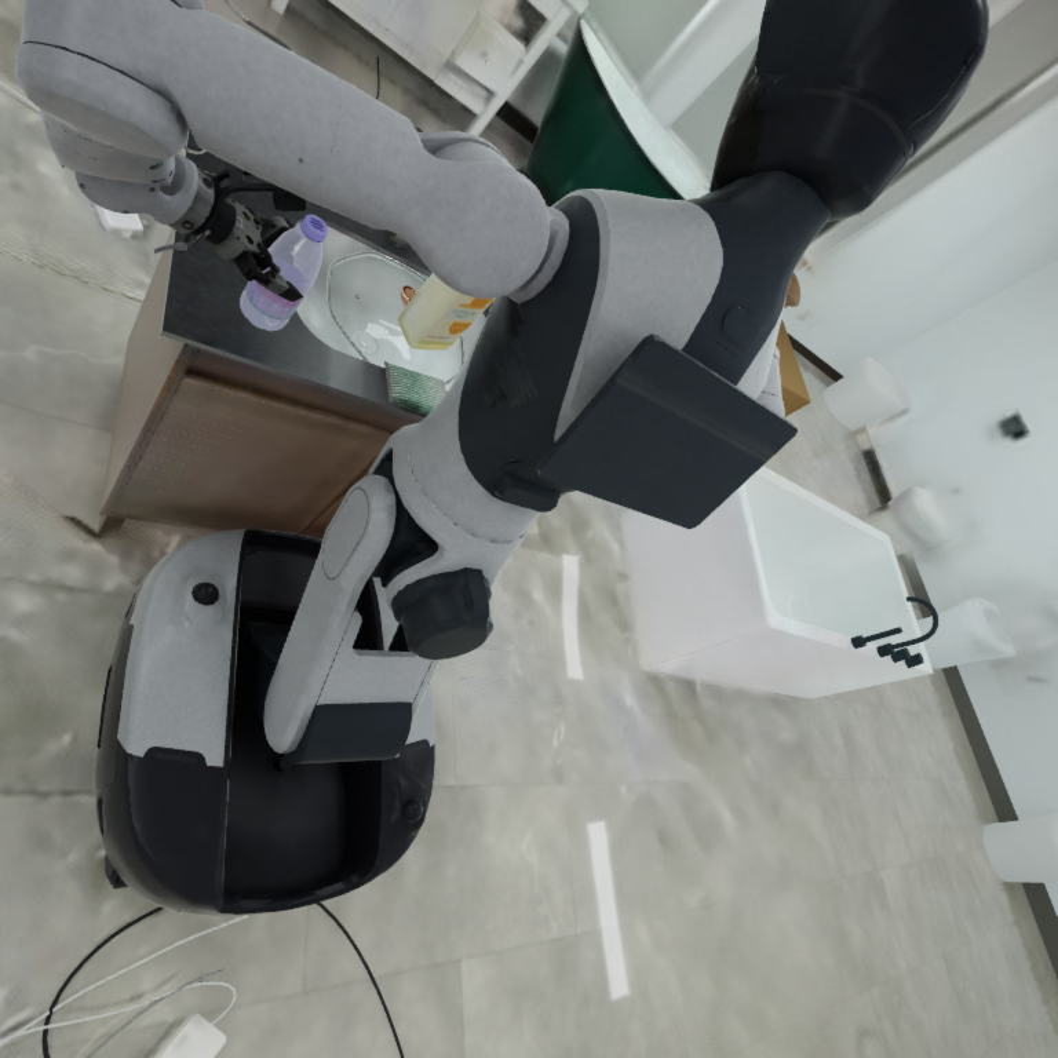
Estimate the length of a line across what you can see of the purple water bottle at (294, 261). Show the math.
True size: about 6.8 cm
Edge pixels: (282, 277), (313, 240)
Apparent size = sqrt((313 - 282)^2 + (277 - 240)^2) = 48 px
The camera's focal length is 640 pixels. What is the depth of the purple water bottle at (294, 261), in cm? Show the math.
Depth = focal length * true size / apparent size = 640 * 6.8 / 48 = 90.7 cm
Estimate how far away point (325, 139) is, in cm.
47.9
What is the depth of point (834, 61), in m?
0.549
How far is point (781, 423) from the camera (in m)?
0.704
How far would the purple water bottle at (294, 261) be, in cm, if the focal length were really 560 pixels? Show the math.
Depth = focal length * true size / apparent size = 560 * 6.8 / 48 = 79.3 cm
